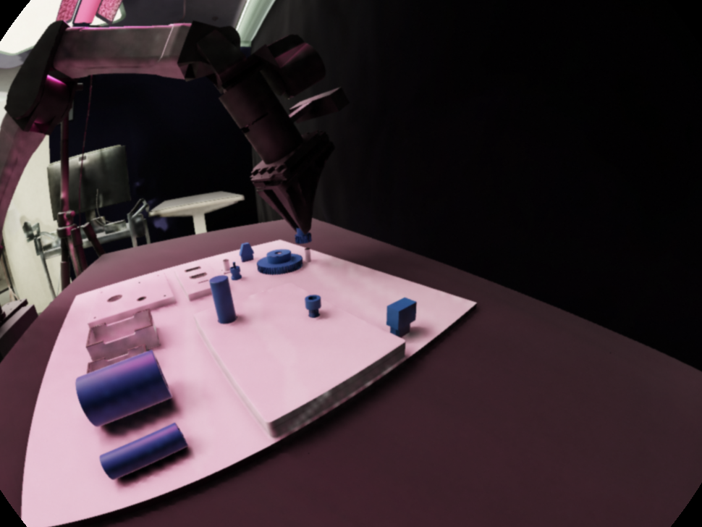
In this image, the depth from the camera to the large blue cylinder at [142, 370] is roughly 126 mm.
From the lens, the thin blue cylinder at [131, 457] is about 85 mm away.
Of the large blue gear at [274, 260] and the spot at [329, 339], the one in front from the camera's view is the spot at [329, 339].
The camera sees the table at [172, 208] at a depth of 1298 mm.
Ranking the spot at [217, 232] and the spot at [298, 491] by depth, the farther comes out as the spot at [217, 232].
